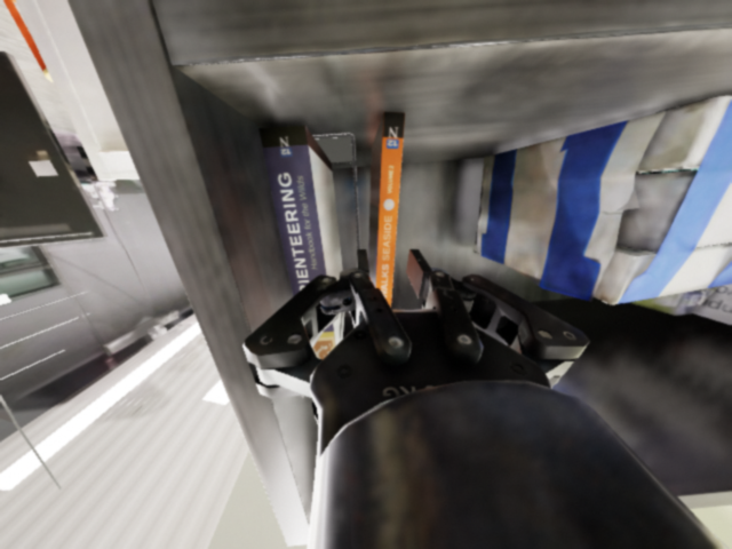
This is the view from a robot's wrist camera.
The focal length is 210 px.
What distance is the point at (263, 313) from the camera at? I need it in inches. Leave out the unit. Answer: 5.4
Report the depth value at the orange paperback at (383, 239). I need it in inches. Leave out the unit. Answer: 6.8
Please give distance of the thick book at (303, 227) from the orange paperback at (383, 239). I need it in inches. Leave out the unit. Answer: 2.6
does the point at (639, 223) sit further than 4 inches away from the lens Answer: Yes.
How far from the camera would you say the thick book at (303, 227) is? I need it in inches. Leave out the unit. Answer: 6.8
What's the depth to the clear bookend at (334, 148)? I need it in inches. Leave out the unit. Answer: 9.1
Compute the depth of the point at (387, 478) in camera coordinates. I need it in inches. Leave out the unit. Answer: 1.3
How much distance separates the camera from the point at (197, 22)? I need it in inches. Leave out the unit. Answer: 3.0
